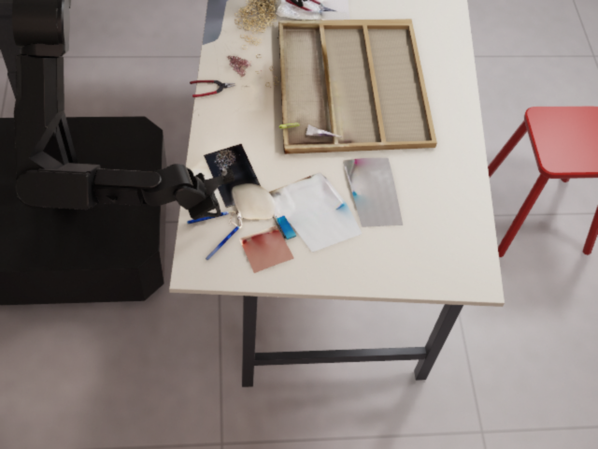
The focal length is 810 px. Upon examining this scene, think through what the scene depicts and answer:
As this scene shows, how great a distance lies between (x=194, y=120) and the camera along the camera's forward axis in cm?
220.9

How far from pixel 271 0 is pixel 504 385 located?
1409 millimetres

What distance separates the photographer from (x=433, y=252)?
79.79 inches

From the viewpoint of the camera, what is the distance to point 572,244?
291.5cm

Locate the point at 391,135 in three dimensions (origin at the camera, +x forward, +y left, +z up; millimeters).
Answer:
(2217, -253, 243)

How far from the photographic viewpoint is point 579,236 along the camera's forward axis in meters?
2.938

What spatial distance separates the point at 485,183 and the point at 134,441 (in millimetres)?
1267

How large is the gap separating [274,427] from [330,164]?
33.52 inches

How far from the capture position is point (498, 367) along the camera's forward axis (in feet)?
8.639

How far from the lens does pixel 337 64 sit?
7.711ft

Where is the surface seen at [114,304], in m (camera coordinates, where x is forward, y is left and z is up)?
(2.665, 0.604, -0.261)

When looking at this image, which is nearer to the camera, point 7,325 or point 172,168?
point 172,168

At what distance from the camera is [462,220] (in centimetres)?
208.6

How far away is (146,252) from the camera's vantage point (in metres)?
2.504

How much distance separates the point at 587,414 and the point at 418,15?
1.353 metres

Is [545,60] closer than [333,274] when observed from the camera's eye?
No

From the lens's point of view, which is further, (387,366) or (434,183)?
(387,366)
